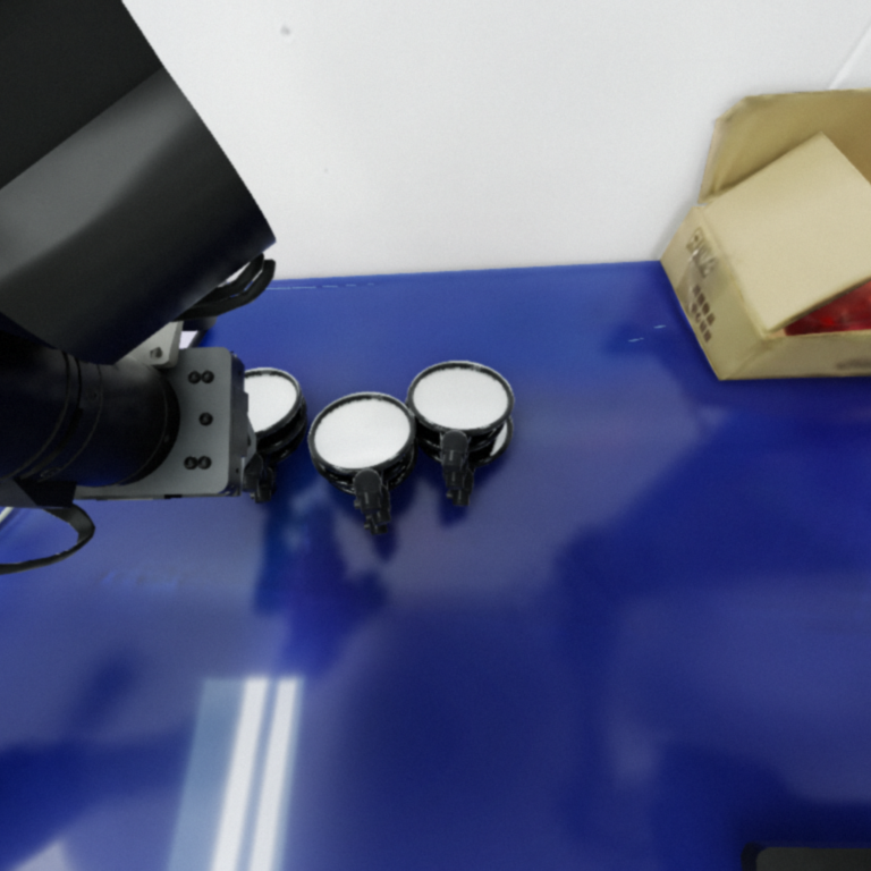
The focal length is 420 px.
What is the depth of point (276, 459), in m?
0.342
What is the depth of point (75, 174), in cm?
8.4
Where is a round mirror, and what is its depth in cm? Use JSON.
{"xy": [453, 402], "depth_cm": 32.1}
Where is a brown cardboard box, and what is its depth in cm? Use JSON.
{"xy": [742, 286], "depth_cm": 34.8}
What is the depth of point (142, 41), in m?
0.079
